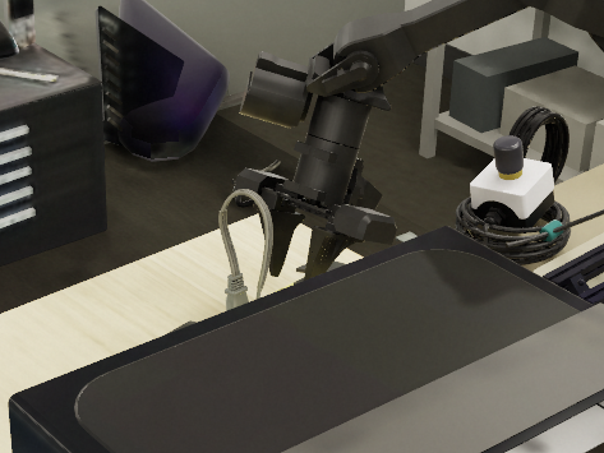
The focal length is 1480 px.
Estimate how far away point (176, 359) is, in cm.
108.6
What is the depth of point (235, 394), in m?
1.05
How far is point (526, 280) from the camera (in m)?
1.20
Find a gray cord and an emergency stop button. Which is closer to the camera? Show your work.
Gray cord: at (221, 217), depth: about 150.0 cm
Emergency stop button: at (515, 185), depth: about 175.6 cm
Depths: 150.0 < 175.6
Closer to the camera: gray cord
